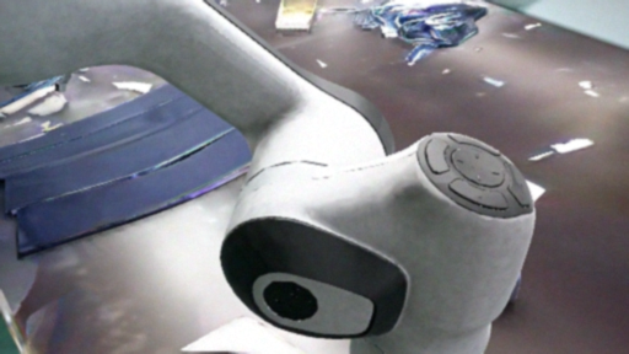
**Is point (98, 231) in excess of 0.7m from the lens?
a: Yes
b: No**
a

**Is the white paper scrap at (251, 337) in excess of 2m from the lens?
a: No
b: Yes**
a

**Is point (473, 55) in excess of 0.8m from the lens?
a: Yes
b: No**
a

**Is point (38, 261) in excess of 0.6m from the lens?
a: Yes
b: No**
a

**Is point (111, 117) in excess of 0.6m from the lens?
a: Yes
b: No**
a

